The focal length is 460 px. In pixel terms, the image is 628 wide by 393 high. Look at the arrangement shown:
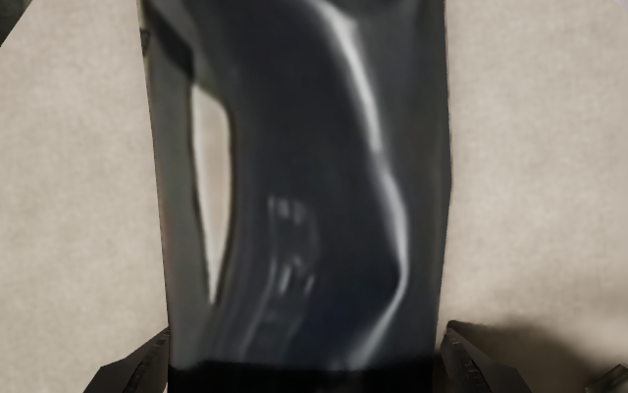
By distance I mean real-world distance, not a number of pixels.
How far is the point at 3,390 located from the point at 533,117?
23.4 centimetres

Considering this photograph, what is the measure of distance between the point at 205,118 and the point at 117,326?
0.302 feet

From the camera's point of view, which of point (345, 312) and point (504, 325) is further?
point (504, 325)

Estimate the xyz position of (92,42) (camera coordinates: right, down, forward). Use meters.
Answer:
(-0.085, -0.059, 0.177)

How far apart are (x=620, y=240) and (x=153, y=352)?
0.176 m

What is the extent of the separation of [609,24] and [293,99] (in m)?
0.125

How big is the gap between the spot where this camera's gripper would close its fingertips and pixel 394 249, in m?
0.048

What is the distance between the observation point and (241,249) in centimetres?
15.4

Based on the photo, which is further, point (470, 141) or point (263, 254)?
point (470, 141)

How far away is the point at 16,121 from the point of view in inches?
7.04

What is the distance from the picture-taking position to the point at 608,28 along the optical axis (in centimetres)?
17.5

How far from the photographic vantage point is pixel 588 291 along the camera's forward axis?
0.592ft

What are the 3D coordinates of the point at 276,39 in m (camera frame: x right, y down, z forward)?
(-0.012, -0.052, 0.152)

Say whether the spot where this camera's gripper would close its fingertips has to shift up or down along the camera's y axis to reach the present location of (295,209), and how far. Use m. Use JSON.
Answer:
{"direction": "up", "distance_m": 0.043}

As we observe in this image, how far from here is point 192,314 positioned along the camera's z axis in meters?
0.151

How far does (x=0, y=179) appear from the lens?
0.180m

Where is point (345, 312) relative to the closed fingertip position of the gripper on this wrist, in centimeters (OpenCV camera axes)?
(1.3, -0.7, -2.4)

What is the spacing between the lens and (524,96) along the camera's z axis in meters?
0.177

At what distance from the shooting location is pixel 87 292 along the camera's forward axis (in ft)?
0.597

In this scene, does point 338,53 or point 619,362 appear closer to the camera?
point 338,53

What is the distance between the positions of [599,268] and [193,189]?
15.6 cm

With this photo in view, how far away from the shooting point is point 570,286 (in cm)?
18.0

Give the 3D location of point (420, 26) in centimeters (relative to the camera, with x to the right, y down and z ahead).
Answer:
(3.6, -5.8, 15.7)

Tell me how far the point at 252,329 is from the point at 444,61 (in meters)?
0.112

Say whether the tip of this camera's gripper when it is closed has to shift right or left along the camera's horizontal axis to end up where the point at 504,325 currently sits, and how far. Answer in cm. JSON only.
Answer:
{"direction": "right", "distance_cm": 7.6}
